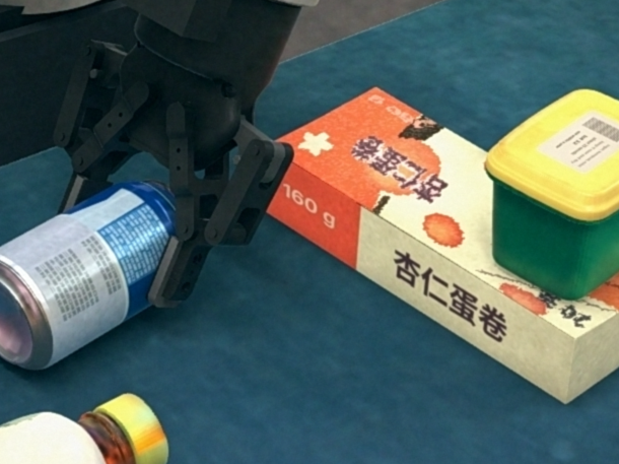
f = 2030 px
The depth of pixel (245, 359) is 104.5 cm.
As far as I can tell, pixel (191, 278) is 103.7 cm from the camera.
From where the picture was taken, the green yellow lidded tub @ (545, 174) is about 98.7 cm away.
The segment joining the green yellow lidded tub @ (545, 174) and pixel (225, 131) has a length of 16.0 cm.
Pixel (267, 277) appears at a camera distance of 110.0 cm.
Going straight from pixel (384, 215) to pixel (224, 411) covers 14.2 cm.
The direct distance between pixel (191, 278) and pixel (466, 268) works out to 14.1 cm.
As far as I can tell, pixel (224, 411) is 101.2 cm from the camera.
